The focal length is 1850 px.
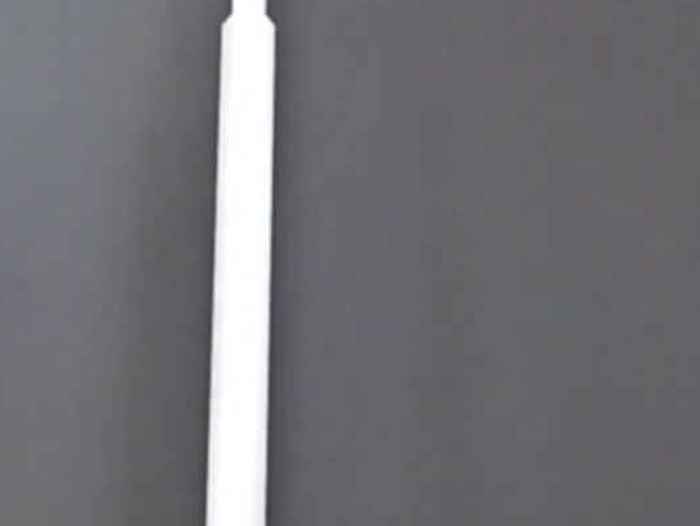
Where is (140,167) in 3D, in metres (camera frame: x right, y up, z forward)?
(-0.016, 0.007, 0.142)

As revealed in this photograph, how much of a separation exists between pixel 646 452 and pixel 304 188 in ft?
0.105

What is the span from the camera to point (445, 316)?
13.3cm

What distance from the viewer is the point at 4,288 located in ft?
0.462

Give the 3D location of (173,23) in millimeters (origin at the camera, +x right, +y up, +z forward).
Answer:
(-14, 19, 145)

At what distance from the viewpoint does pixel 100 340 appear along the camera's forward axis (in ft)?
0.452

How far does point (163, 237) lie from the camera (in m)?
0.139

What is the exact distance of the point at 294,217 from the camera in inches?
5.42

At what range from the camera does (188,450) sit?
13.4 centimetres

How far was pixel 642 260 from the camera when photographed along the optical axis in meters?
0.131

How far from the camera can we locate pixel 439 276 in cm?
13.4
